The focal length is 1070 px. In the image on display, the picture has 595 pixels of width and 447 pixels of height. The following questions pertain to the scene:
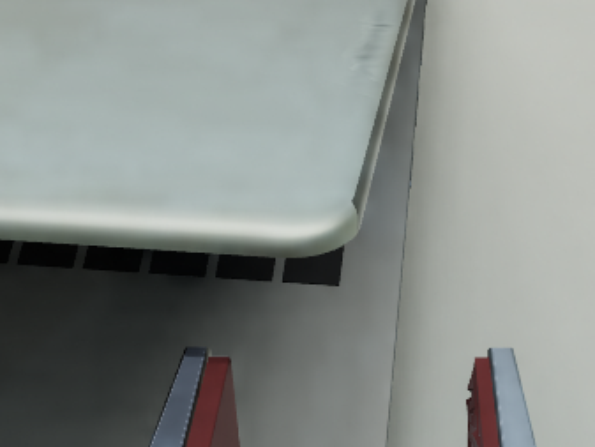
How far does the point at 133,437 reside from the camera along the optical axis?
0.904ft

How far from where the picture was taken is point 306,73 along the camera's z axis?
0.607ft

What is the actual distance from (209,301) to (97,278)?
32mm

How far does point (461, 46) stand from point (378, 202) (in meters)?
0.07

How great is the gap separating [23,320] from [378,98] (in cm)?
15.4

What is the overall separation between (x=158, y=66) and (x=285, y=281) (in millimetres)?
116

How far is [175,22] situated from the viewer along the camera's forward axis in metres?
0.21

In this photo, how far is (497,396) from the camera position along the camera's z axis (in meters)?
0.14

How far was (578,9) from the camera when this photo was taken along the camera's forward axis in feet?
1.15

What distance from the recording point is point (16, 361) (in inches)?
11.38

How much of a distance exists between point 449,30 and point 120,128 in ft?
0.69

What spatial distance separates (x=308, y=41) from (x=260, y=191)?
6.9cm

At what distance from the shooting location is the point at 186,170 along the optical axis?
0.15m

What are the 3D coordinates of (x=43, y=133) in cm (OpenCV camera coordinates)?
(-3.7, -1.3, 15.8)

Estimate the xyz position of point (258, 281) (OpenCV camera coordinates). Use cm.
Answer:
(-1.0, 1.6, 29.4)

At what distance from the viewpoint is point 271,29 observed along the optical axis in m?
0.21

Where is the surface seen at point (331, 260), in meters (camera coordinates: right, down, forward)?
(0.009, 0.010, 0.294)

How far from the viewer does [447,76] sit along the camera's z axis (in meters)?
0.34
